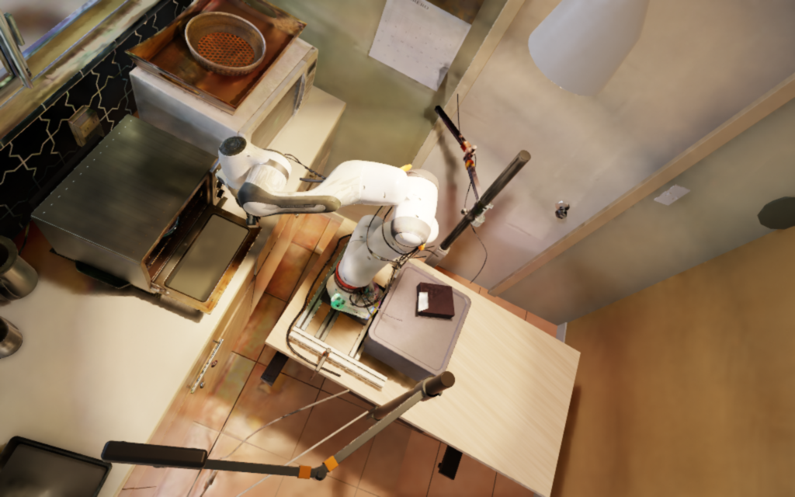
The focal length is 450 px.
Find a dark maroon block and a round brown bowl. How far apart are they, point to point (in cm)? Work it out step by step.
Dark maroon block: pixel (442, 303), depth ≈ 163.5 cm
Round brown bowl: pixel (241, 41), depth ≈ 157.4 cm
Difference across the image ≈ 116.1 cm
Depth difference = 163.5 − 157.4 = 6.1 cm
Total distance = √(difference across the image² + depth difference²) = √(116.1² + 6.1²) = 116.3 cm
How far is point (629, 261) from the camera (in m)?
2.287
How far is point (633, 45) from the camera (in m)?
0.630
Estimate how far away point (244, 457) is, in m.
2.123
